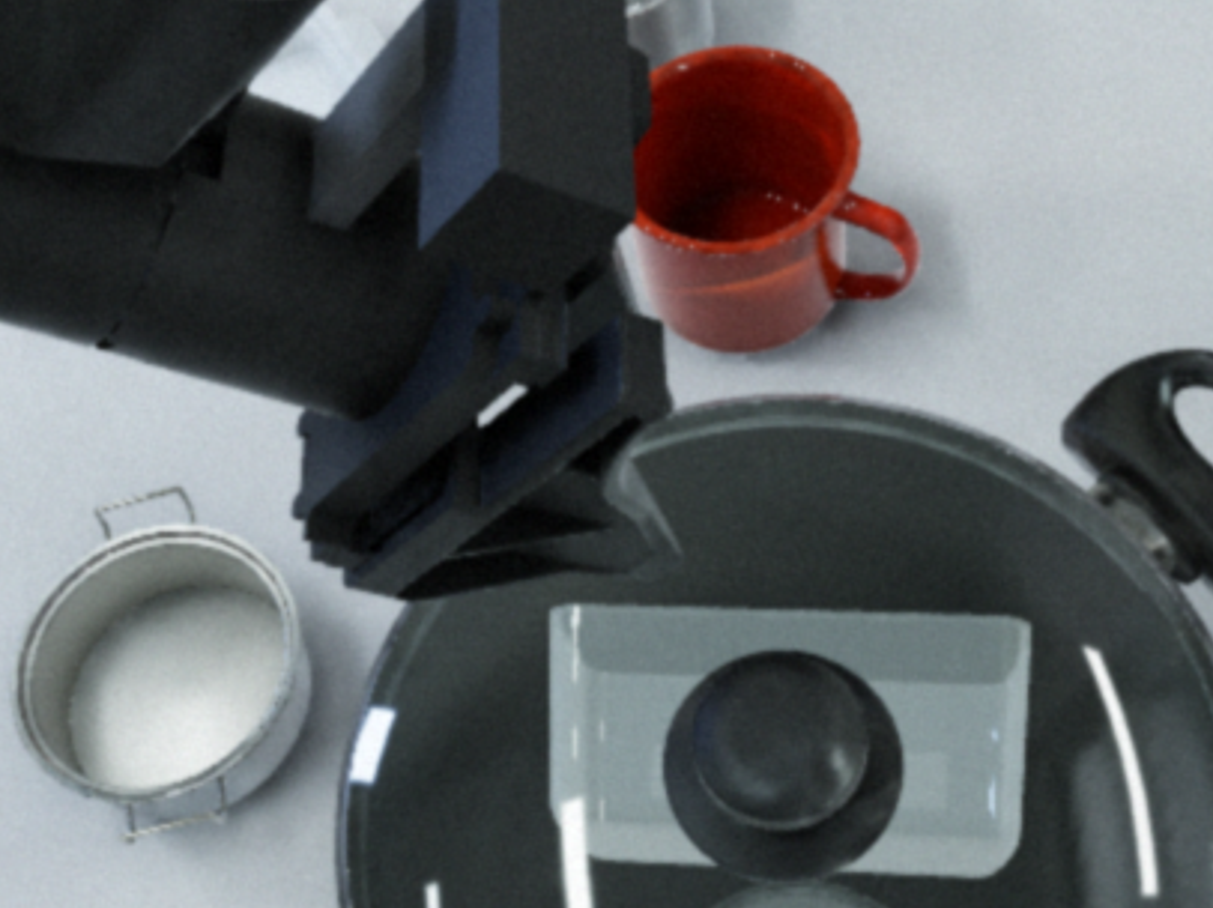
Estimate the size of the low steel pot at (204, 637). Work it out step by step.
True span ≈ 9.9 cm
Opposite edges: (56, 779), (262, 554)
Span in pixels = sqrt((262 - 56)^2 + (779 - 554)^2) = 305 px
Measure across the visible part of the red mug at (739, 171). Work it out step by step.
True span ≈ 11.1 cm
Opposite edges: (687, 54), (809, 329)
Span in pixels = sqrt((809 - 687)^2 + (329 - 54)^2) = 301 px
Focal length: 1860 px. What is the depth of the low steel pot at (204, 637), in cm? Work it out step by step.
Depth = focal length * true span / span in pixels = 1860 * 9.9 / 305 = 60.4 cm
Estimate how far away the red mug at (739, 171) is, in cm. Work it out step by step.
Depth = focal length * true span / span in pixels = 1860 * 11.1 / 301 = 68.6 cm
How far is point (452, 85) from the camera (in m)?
0.303
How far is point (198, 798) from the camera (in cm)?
62.1
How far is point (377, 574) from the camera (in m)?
0.397
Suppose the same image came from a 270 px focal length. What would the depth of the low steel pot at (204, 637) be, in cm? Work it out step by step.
Depth = focal length * true span / span in pixels = 270 * 9.9 / 305 = 8.8 cm
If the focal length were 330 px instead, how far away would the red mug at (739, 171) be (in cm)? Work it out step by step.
Depth = focal length * true span / span in pixels = 330 * 11.1 / 301 = 12.2 cm
